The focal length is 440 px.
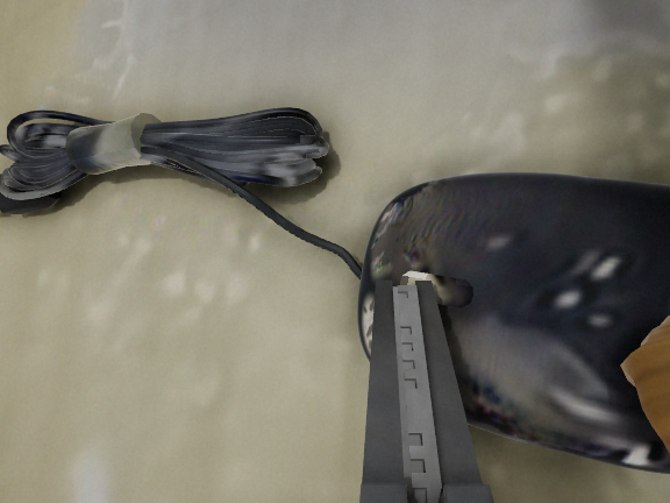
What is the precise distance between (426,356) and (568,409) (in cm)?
3.1

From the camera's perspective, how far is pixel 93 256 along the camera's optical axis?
0.546 ft

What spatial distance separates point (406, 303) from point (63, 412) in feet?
0.462

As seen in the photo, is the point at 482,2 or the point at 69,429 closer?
the point at 482,2

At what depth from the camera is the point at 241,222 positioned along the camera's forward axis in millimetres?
149

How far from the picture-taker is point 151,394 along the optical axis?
0.506 ft

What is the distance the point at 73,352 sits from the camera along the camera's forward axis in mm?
166

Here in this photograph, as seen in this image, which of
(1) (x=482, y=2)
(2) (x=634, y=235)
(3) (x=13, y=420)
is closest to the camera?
(2) (x=634, y=235)

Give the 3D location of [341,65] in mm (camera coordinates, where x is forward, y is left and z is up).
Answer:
(142, -2, 59)

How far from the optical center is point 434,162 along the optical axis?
13.0 centimetres

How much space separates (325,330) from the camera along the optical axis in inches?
5.38

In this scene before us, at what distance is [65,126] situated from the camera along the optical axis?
0.163 meters

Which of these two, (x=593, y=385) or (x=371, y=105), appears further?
(x=371, y=105)

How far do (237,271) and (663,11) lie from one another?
144mm

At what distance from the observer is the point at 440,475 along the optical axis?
6.1 cm

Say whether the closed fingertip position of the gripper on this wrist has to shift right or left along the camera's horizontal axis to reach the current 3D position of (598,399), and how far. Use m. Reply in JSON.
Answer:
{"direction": "right", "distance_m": 0.035}

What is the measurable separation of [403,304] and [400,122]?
68 millimetres

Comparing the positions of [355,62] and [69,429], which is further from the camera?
[69,429]

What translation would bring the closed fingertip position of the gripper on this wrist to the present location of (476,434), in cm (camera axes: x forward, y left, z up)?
(2.3, -2.4, -3.9)

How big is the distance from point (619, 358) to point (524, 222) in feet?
0.103

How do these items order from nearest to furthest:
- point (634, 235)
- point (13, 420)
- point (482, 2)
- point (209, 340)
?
1. point (634, 235)
2. point (482, 2)
3. point (209, 340)
4. point (13, 420)

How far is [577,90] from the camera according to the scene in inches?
4.67

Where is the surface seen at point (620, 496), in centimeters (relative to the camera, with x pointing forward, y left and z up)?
(10.8, -7.3, -6.3)

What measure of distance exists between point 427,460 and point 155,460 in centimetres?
12.1

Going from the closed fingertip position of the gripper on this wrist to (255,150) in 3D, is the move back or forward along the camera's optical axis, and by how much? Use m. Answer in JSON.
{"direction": "forward", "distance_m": 0.031}

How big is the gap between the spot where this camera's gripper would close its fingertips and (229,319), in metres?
0.071

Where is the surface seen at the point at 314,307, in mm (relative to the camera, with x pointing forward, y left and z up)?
(138, 6, -17)
